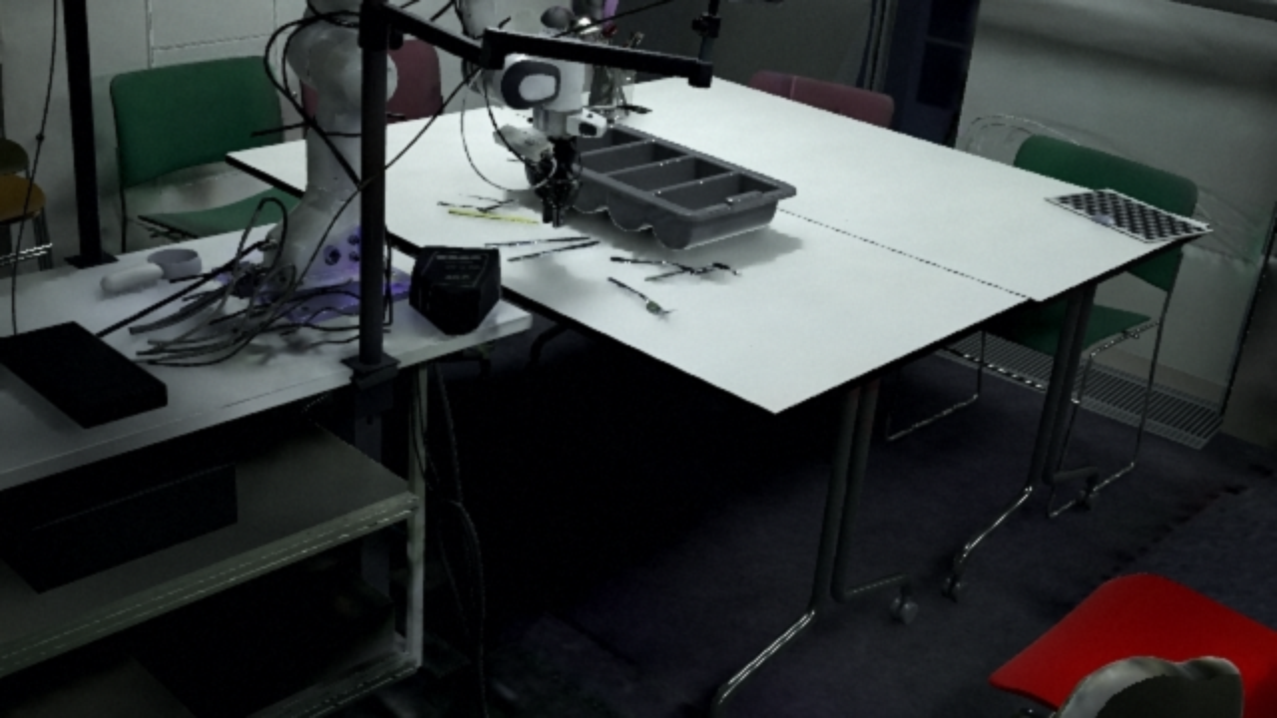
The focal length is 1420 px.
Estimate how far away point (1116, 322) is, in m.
3.33
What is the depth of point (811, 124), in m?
3.61
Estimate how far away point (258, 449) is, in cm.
243.9
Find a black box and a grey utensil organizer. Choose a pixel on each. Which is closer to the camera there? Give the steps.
Black box: pixel (467, 294), depth ~ 220.1 cm
Grey utensil organizer: pixel (719, 200), depth ~ 282.4 cm
Comparison: 220.1 < 282.4
Answer: black box
